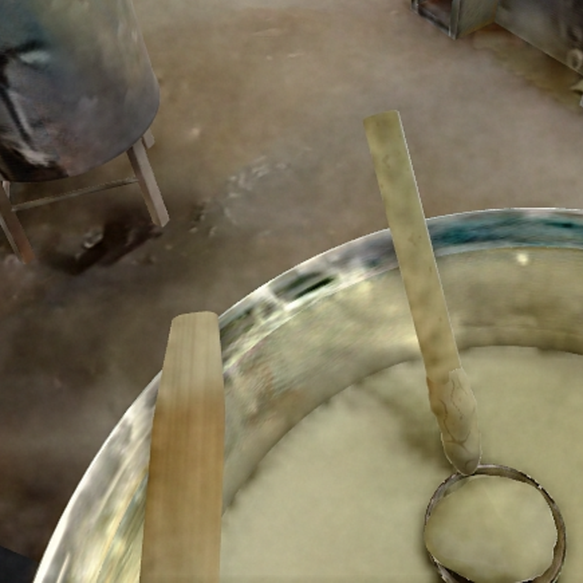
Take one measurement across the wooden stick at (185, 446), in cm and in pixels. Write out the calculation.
Physical span ≈ 4.4 cm
Edges: (150, 446), (223, 448)
Apparent span = √((223 − 150)² + (448 − 446)²) = 73 px
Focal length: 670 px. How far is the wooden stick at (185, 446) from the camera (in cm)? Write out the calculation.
Depth = focal length × physical span ÷ apparent span = 670 × 4.4 ÷ 73 = 40.4 cm
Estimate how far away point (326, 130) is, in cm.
160.4
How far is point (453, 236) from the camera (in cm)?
49.9
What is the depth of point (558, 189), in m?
1.49
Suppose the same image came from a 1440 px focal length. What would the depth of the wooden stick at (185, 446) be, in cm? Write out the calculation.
Depth = focal length × physical span ÷ apparent span = 1440 × 4.4 ÷ 73 = 86.8 cm
